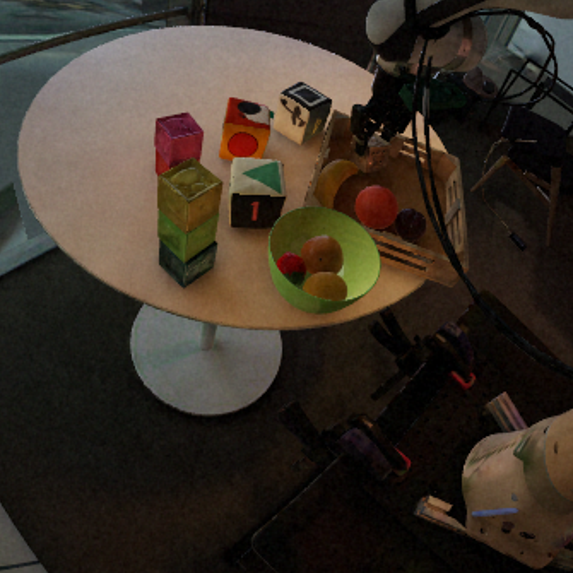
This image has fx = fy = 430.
Operator: How far from the multicoloured patterned cube located at (248,129) is the black chair located at (546,151)?
Robot: Approximately 2222mm.
Operator: Answer this for the image: the green triangle cube located at (254,183) closer to the camera than the black chair located at (546,151)? Write 1 for yes and 0 for no.
Robot: 1
Operator: is the magenta cube located at (178,135) further away than 460mm from cam
Write 1 for yes and 0 for no.
Robot: 1
Operator: distance camera the multicoloured patterned cube located at (248,129)
Robot: 665mm.
